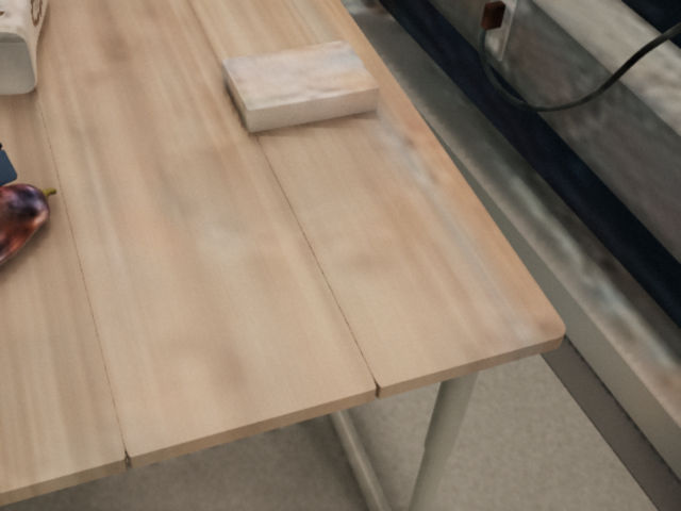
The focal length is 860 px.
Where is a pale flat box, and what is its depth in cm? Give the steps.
Pixel: (305, 98)
Opposite edges: (230, 97), (370, 73)
Size in pixels = √((370 - 230)² + (97 - 73)²) = 142 px
Real size ≈ 11.8 cm
Distance from the camera = focal length × real size / size in pixels = 860 × 11.8 / 142 = 71.5 cm
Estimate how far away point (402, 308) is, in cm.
57.5
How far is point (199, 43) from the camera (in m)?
0.773
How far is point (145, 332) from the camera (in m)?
0.545
